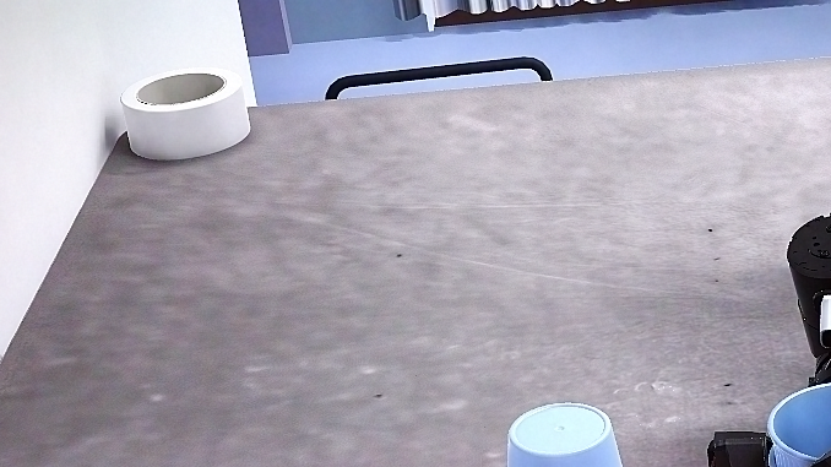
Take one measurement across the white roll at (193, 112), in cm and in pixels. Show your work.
Physical size ≈ 10.6 cm
Endpoints: (126, 125), (245, 102)
Size in the image = √((245 − 126)² + (125 − 102)²) = 121 px
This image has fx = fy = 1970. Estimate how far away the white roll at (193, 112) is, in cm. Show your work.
Distance = focal length × physical size ÷ size in the image = 1970 × 10.6 ÷ 121 = 172.6 cm
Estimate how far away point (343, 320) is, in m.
1.43
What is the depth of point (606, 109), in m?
1.76
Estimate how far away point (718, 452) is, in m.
1.08
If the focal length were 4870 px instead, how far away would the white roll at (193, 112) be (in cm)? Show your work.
Distance = focal length × physical size ÷ size in the image = 4870 × 10.6 ÷ 121 = 426.6 cm
